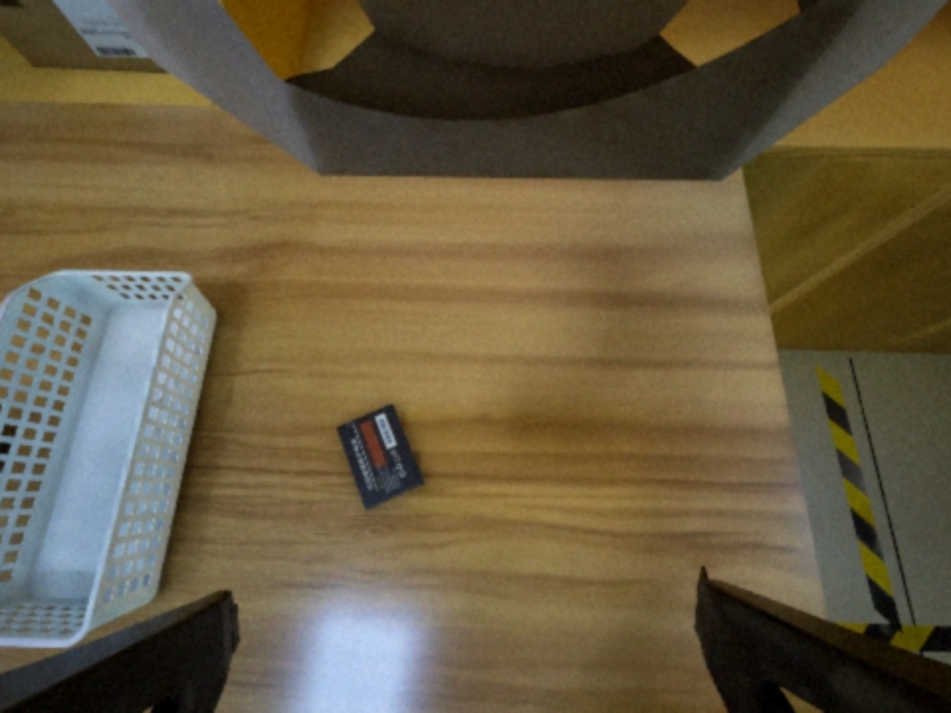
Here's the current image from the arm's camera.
Expressed in the hand's own frame, the displacement to the spot at x=397, y=179 is 0.071m left, 0.178m up and 0.407m forward.
The black battery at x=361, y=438 sits 0.297m from the gripper's fingertips.
To grasp the white plastic basket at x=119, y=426, the jaws have to slide left.
Laterally, the spot at x=413, y=593 lies away from the gripper tips by 0.041m left.
Relative to the gripper, the spot at x=660, y=539 is on the right.
Looking through the camera, the white plastic basket is about 0.388m away.
